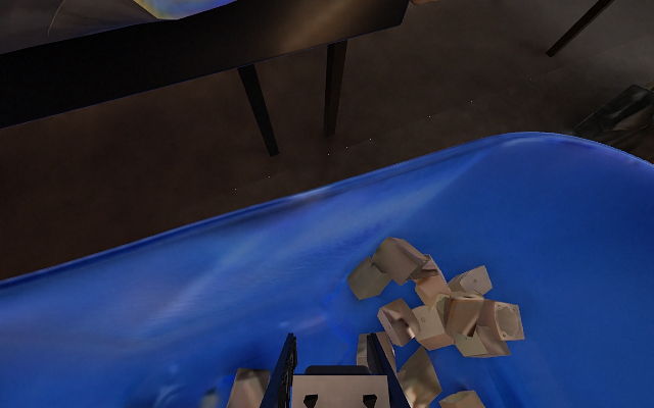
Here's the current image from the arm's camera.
Question: Roughly how far is the spot at x=606, y=212 from the spot at x=97, y=371 in the actual scene?
(a) 47.8 centimetres
(b) 307.7 centimetres
(c) 165.4 centimetres
(d) 88.9 centimetres
Answer: a

Question: If I drew a straight line from the spot at x=233, y=55 to the spot at x=194, y=266, how long would it be?
(a) 8.6 centimetres
(b) 13.0 centimetres
(c) 5.7 centimetres
(d) 3.8 centimetres
Answer: b

Question: the depth at the spot at x=78, y=235?
(a) 131.4 centimetres
(b) 70.0 centimetres
Answer: b

